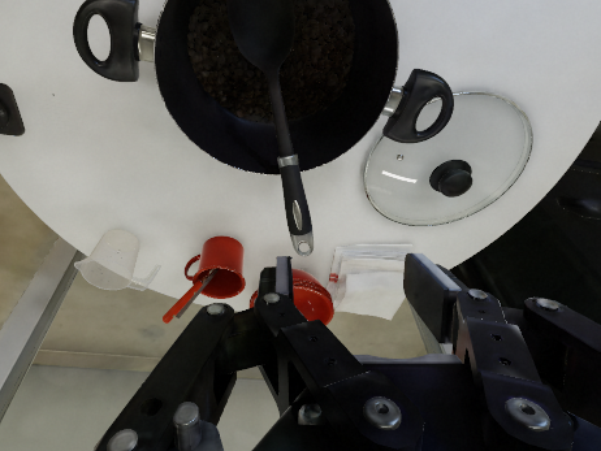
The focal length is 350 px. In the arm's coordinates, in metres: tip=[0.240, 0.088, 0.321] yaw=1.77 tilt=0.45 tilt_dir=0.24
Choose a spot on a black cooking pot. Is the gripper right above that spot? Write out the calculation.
Black cooking pot: at (333, 129)
Where the gripper would land: (295, 48)
Gap right in the picture: about 0.048 m
Gap up in the picture: about -0.089 m
Picture right, in the arm's axes = (cos(yaw), sin(yaw)) = (cos(1.77), sin(1.77)) = (-0.198, 0.980)
Picture up, in the arm's axes = (-sin(yaw), cos(yaw)) = (-0.980, -0.198)
Move = gap right * picture right + gap up * picture up = 0.048 * (-0.198, 0.980) + (-0.089) * (-0.980, -0.198) = (0.078, 0.065) m
New position = tip + move = (0.240, 0.088) + (0.078, 0.065) = (0.318, 0.153) m
Distance to move = sqrt(0.078^2 + 0.065^2) = 0.102 m
Lined up (within 0.02 m)? 0.102 >= 0.02, so no
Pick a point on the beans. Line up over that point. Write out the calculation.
Beans: at (308, 7)
Where the gripper would land: (295, 48)
Gap right in the picture: about 0.014 m
Gap up in the picture: about 0.047 m
Picture right, in the arm's axes = (cos(yaw), sin(yaw)) = (cos(1.77), sin(1.77)) = (-0.198, 0.980)
Picture up, in the arm's axes = (-sin(yaw), cos(yaw)) = (-0.980, -0.198)
Move = gap right * picture right + gap up * picture up = 0.014 * (-0.198, 0.980) + 0.047 * (-0.980, -0.198) = (-0.049, 0.004) m
New position = tip + move = (0.240, 0.088) + (-0.049, 0.004) = (0.191, 0.092) m
Distance to move = sqrt((-0.049)^2 + 0.004^2) = 0.049 m
Lined up to begin with (within 0.02 m)? 0.049 >= 0.02, so no
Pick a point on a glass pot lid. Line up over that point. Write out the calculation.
Glass pot lid: at (423, 169)
Where the gripper would land: (295, 48)
Gap right in the picture: about 0.191 m
Gap up in the picture: about -0.172 m
Picture right, in the arm's axes = (cos(yaw), sin(yaw)) = (cos(1.77), sin(1.77)) = (-0.198, 0.980)
Picture up, in the arm's axes = (-sin(yaw), cos(yaw)) = (-0.980, -0.198)
Move = gap right * picture right + gap up * picture up = 0.191 * (-0.198, 0.980) + (-0.172) * (-0.980, -0.198) = (0.131, 0.221) m
New position = tip + move = (0.240, 0.088) + (0.131, 0.221) = (0.371, 0.309) m
Distance to move = sqrt(0.131^2 + 0.221^2) = 0.257 m
Lined up to begin with (within 0.02 m)? 0.257 >= 0.02, so no
